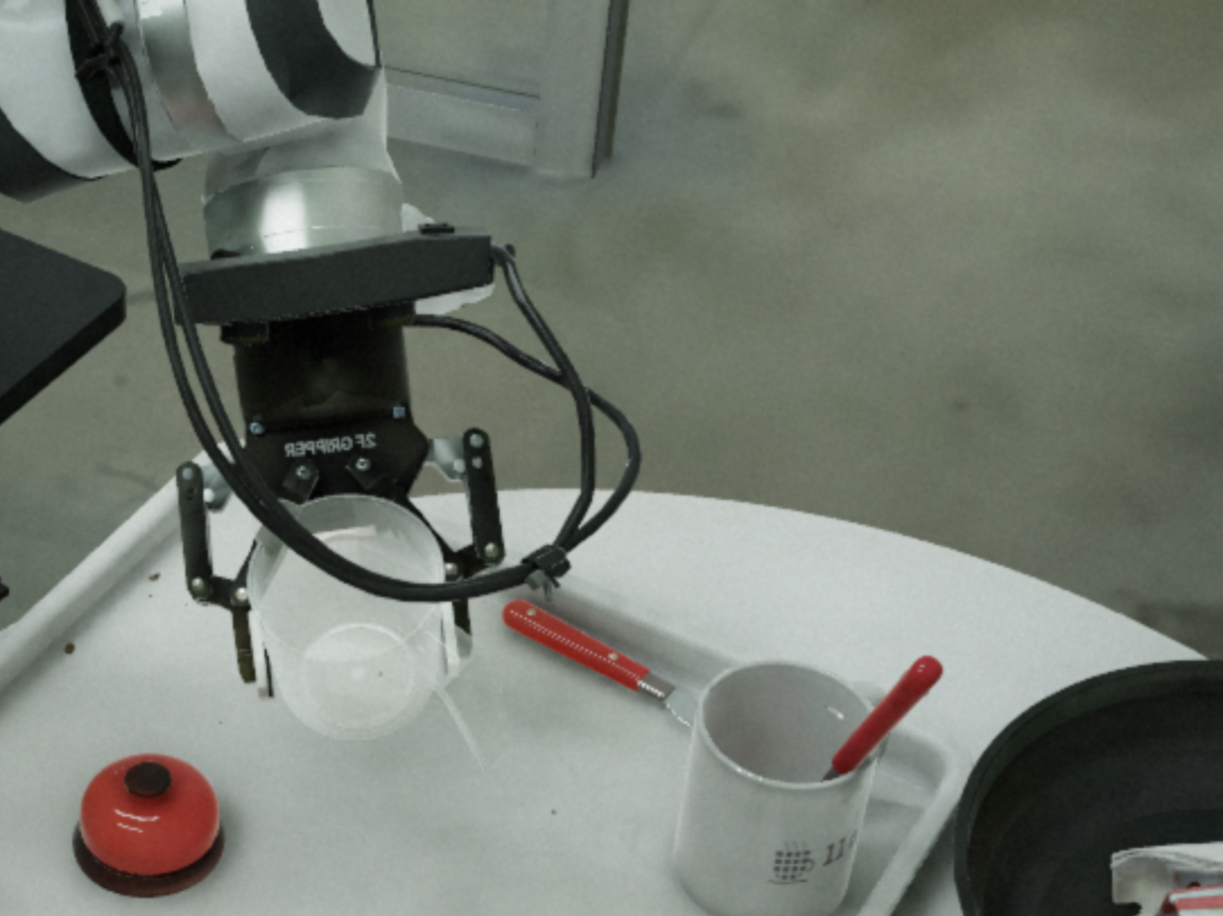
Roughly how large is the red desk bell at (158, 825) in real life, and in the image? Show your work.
Actual span ≈ 6.8 cm
Edges: (77, 825), (223, 825)
Span in pixels = 223 - 77 = 146 px
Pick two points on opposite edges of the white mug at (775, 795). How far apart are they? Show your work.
Actual span ≈ 8.2 cm
Edges: (687, 771), (863, 820)
Span in pixels = sqrt((863 - 687)^2 + (820 - 771)^2) = 183 px
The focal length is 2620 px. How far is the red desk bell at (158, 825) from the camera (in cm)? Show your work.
Depth = focal length * actual span / span in pixels = 2620 * 6.8 / 146 = 122.0 cm
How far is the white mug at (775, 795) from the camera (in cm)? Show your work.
Depth = focal length * actual span / span in pixels = 2620 * 8.2 / 183 = 117.4 cm
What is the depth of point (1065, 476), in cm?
264.4
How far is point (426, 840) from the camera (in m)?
1.243
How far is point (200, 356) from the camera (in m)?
0.965
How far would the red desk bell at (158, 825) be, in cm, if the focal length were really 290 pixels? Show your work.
Depth = focal length * actual span / span in pixels = 290 * 6.8 / 146 = 13.5 cm
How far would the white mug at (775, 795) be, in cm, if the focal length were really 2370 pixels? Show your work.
Depth = focal length * actual span / span in pixels = 2370 * 8.2 / 183 = 106.2 cm
